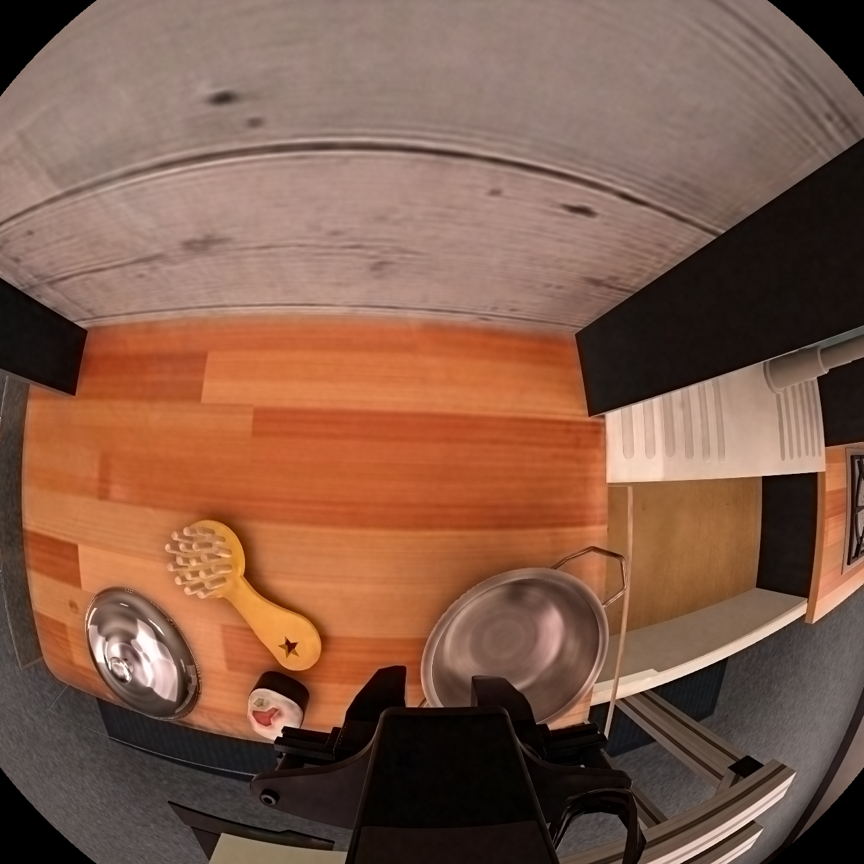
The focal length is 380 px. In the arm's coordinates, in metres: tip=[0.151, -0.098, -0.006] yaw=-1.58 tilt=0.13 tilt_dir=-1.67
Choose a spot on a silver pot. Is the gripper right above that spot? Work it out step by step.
Silver pot: at (536, 627)
Spot straight below the gripper: (431, 670)
Gap right in the picture ≈ 0.061 m
Gap up in the picture ≈ 0.005 m
Picture right, in the arm's axes = (cos(yaw), sin(yaw)) = (cos(-1.58), sin(-1.58)) = (-0.009, -1.000)
Picture up, in the arm's axes = (-sin(yaw), cos(yaw)) = (1.000, -0.009)
Move = gap right × picture right + gap up × picture up = 0.061 × (-0.009, -1.000) + 0.005 × (1.000, -0.009) = (0.004, -0.061) m
Goal = tip + move = (0.151, -0.098) + (0.004, -0.061) = (0.155, -0.159) m
Length of the move = √(0.004² + (-0.061)²) = 0.061 m
Lined up (within 0.02 m)? 0.061 ≥ 0.02, so no
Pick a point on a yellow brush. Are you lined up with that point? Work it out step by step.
Yellow brush: at (208, 549)
Spot straight below the gripper: (431, 670)
Gap right in the picture ≈ -0.108 m
Gap up in the picture ≈ 0.050 m
Picture right, in the arm's axes = (cos(yaw), sin(yaw)) = (cos(-1.58), sin(-1.58)) = (-0.009, -1.000)
Picture up, in the arm's axes = (-sin(yaw), cos(yaw)) = (1.000, -0.009)
Move = gap right × picture right + gap up × picture up = -0.108 × (-0.009, -1.000) + 0.050 × (1.000, -0.009) = (0.051, 0.108) m
Goal = tip + move = (0.151, -0.098) + (0.051, 0.108) = (0.202, 0.010) m
Length of the move = √(0.051² + 0.108²) = 0.119 m
Lined up (within 0.02 m)? 0.119 ≥ 0.02, so no
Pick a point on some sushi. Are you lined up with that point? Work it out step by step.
Sushi: at (271, 703)
Spot straight below the gripper: (431, 670)
Gap right in the picture ≈ -0.078 m
Gap up in the picture ≈ -0.027 m
Picture right, in the arm's axes = (cos(yaw), sin(yaw)) = (cos(-1.58), sin(-1.58)) = (-0.009, -1.000)
Picture up, in the arm's axes = (-sin(yaw), cos(yaw)) = (1.000, -0.009)
Move = gap right × picture right + gap up × picture up = -0.078 × (-0.009, -1.000) + (-0.027) × (1.000, -0.009) = (-0.026, 0.078) m
Goal = tip + move = (0.151, -0.098) + (-0.026, 0.078) = (0.125, -0.020) m
Length of the move = √((-0.026)² + 0.078²) = 0.082 m
Lined up (within 0.02 m)? 0.082 ≥ 0.02, so no
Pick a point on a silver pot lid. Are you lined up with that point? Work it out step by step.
Silver pot lid: at (156, 651)
Spot straight below the gripper: (431, 670)
Gap right in the picture ≈ -0.150 m
Gap up in the picture ≈ -0.013 m, after correcting for the viewing angle (in raw pixels, the point is above the landing spot)
Picture right, in the arm's axes = (cos(yaw), sin(yaw)) = (cos(-1.58), sin(-1.58)) = (-0.009, -1.000)
Picture up, in the arm's axes = (-sin(yaw), cos(yaw)) = (1.000, -0.009)
Move = gap right × picture right + gap up × picture up = -0.150 × (-0.009, -1.000) + (-0.013) × (1.000, -0.009) = (-0.012, 0.150) m
Goal = tip + move = (0.151, -0.098) + (-0.012, 0.150) = (0.139, 0.052) m
Length of the move = √((-0.012)² + 0.150²) = 0.150 m
Lined up (within 0.02 m)? 0.150 ≥ 0.02, so no
